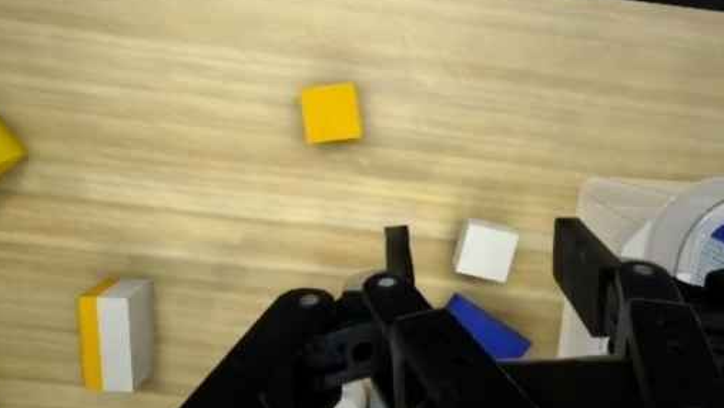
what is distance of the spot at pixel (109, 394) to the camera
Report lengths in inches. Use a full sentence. The estimated depth of the spot at pixel (109, 394) from the camera is 14.9 inches.
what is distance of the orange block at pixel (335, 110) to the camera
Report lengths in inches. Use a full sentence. The estimated depth of the orange block at pixel (335, 110) from the camera is 11.8 inches.
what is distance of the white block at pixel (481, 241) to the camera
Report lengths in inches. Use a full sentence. The estimated depth of the white block at pixel (481, 241) from the camera is 12.3 inches.
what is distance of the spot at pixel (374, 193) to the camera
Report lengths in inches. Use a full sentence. The estimated depth of the spot at pixel (374, 193) from the camera is 13.2 inches.
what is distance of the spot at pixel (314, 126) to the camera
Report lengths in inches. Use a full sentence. The estimated depth of the spot at pixel (314, 126) from the camera is 11.9 inches.
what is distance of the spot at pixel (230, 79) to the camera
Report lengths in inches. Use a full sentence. The estimated depth of the spot at pixel (230, 79) from the camera is 12.8 inches.
